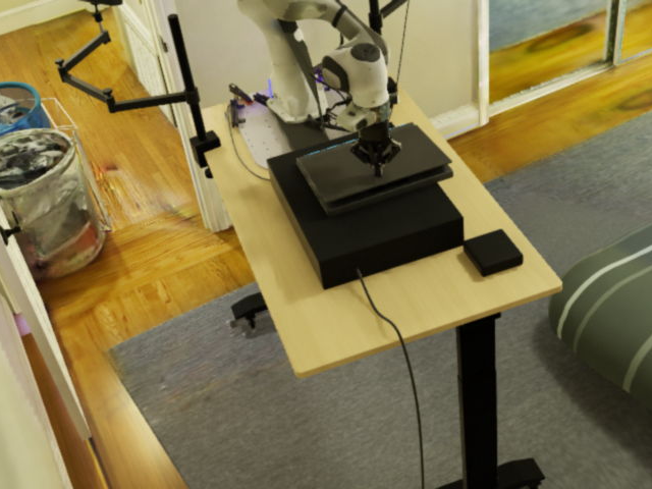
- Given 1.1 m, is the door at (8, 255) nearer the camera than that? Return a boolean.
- false
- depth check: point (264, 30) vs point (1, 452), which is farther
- point (264, 30)
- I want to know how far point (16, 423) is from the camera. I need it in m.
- approx. 2.27 m
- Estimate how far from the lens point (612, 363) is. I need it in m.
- approx. 2.82 m
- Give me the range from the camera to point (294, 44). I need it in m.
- approx. 2.71 m
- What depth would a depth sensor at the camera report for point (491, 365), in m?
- approx. 2.35 m
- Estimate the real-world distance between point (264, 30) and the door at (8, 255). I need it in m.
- approx. 0.98 m
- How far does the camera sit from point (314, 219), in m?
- approx. 2.31 m
